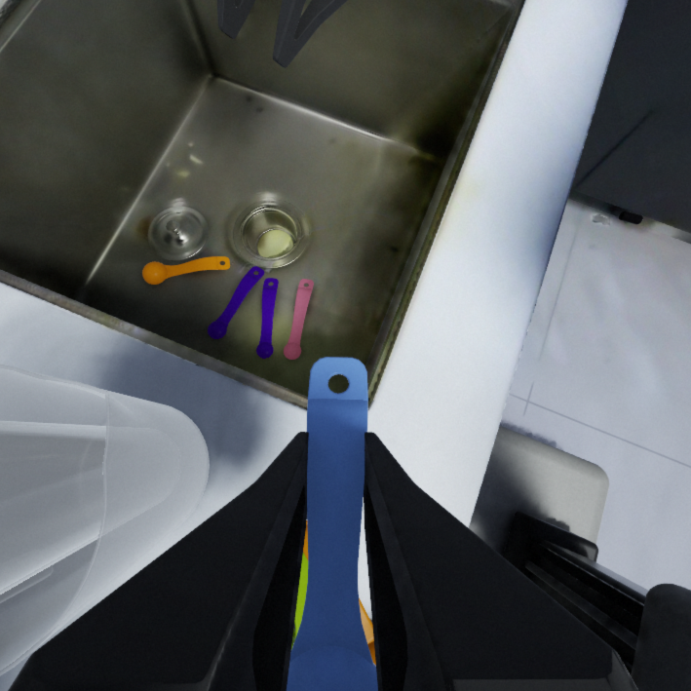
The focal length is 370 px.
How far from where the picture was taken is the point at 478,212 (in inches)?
10.77

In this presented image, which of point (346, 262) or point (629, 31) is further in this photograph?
point (629, 31)

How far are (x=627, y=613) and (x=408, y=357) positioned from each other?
50.7 centimetres

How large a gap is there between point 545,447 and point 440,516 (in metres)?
0.89

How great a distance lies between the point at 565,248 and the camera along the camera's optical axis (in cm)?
112.2

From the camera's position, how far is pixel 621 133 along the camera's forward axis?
2.789 feet

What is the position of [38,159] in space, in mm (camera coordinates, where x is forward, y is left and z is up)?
(359, 295, 180)

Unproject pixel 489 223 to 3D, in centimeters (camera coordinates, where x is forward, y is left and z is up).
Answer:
(27.2, -10.6, 8.9)

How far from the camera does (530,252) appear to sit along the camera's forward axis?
0.880 ft

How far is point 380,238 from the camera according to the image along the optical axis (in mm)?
499

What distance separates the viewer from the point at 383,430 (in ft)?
0.79

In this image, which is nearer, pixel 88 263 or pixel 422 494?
pixel 422 494

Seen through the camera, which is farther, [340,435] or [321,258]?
[321,258]

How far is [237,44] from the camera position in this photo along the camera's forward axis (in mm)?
482

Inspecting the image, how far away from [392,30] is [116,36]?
0.29m

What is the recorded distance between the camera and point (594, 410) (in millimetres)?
1025
